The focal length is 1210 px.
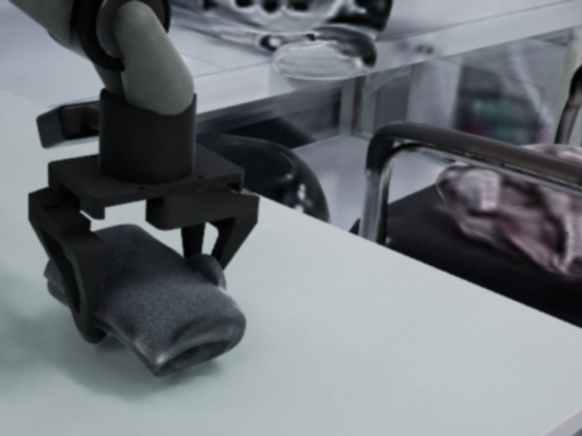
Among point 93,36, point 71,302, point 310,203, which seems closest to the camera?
point 93,36

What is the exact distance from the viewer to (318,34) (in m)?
1.89

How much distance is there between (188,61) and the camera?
70.20 inches

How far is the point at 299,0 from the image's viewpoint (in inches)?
75.35

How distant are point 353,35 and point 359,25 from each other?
0.07 metres

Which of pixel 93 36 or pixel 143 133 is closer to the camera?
pixel 93 36

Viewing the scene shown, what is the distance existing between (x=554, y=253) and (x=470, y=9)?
0.79 metres

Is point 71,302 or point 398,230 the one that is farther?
point 398,230

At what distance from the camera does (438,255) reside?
1680mm

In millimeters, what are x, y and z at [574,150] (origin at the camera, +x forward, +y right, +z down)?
(1803, 422, -100)

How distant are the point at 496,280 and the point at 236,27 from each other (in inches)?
23.29

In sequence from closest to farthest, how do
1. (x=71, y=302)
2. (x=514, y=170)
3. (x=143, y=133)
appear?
(x=143, y=133), (x=71, y=302), (x=514, y=170)

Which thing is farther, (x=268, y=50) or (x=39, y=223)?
(x=268, y=50)

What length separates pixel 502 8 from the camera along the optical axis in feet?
7.53

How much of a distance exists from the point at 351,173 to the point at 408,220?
0.94 m

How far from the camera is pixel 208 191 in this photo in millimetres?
713

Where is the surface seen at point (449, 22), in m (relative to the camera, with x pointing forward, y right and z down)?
(2.150, 0.281, -0.348)

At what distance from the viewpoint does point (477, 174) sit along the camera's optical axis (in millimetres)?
1729

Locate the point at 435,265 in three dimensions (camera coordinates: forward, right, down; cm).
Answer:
(166.4, 19.8, 6.5)

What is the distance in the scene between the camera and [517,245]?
164.3cm

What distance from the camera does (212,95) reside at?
1.73m

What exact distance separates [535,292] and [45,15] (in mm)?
1067

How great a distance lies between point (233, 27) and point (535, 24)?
708mm
